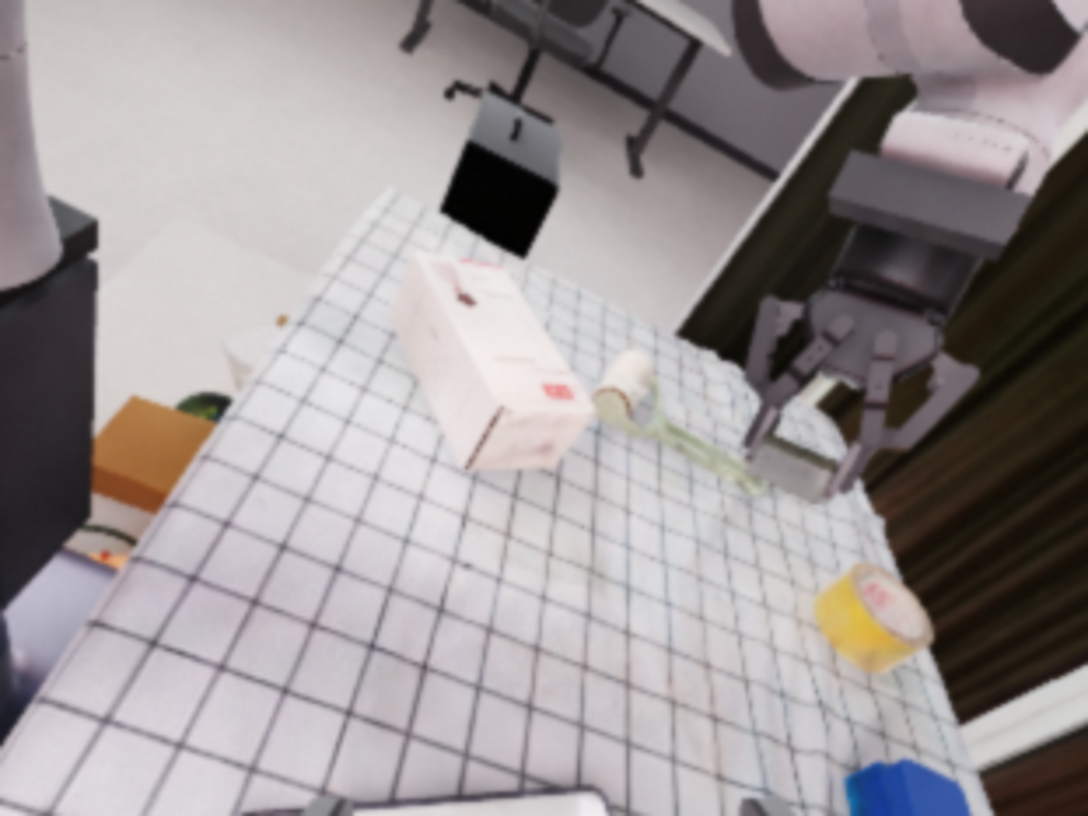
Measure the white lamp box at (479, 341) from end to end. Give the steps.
Physical span ~ 21.8 cm
Endpoints: (436, 255), (542, 467)
Span in pixels = sqrt((542 - 436)**2 + (467 - 255)**2) = 237 px
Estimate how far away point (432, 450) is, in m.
0.581
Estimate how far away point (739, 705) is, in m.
0.545
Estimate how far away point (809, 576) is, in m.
0.709
